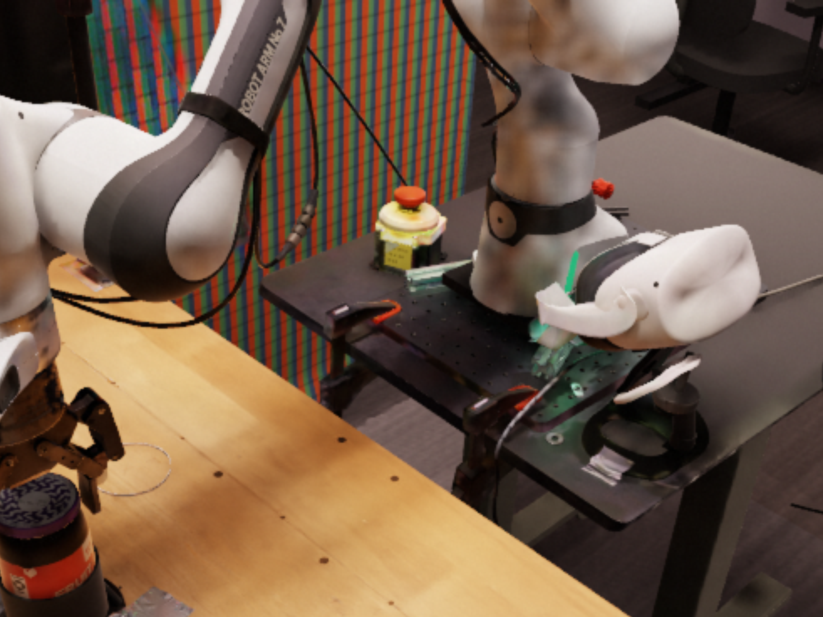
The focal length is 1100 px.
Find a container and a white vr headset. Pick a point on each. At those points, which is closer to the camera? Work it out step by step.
Container: pixel (39, 570), depth ≈ 83.8 cm
White vr headset: pixel (686, 307), depth ≈ 104.6 cm
Compare the depths: 83.8 < 104.6
Closer: container
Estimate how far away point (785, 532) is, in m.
2.330
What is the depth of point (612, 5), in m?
1.039
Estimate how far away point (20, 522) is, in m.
0.822
